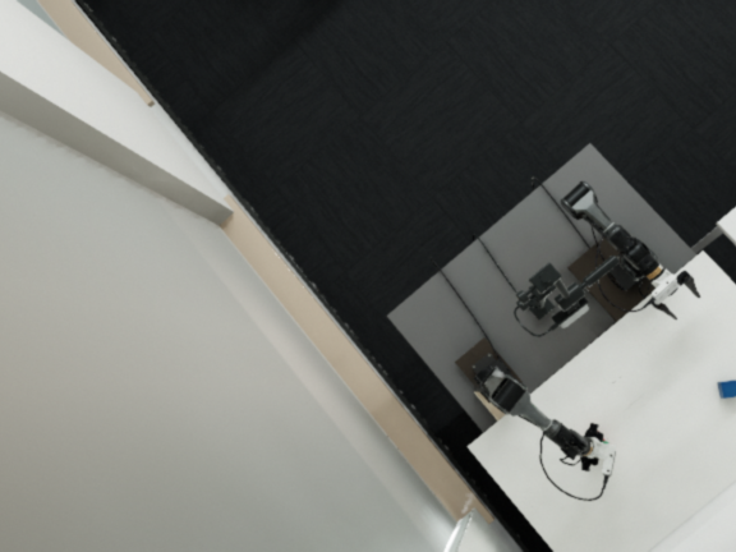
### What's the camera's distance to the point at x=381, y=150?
12.2 feet

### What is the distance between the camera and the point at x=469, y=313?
9.4 feet

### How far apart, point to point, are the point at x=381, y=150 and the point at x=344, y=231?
1.3 feet

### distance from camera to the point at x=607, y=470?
8.1 feet

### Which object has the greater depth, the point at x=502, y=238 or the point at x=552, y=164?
the point at x=552, y=164

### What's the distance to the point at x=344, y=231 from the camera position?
12.2 feet

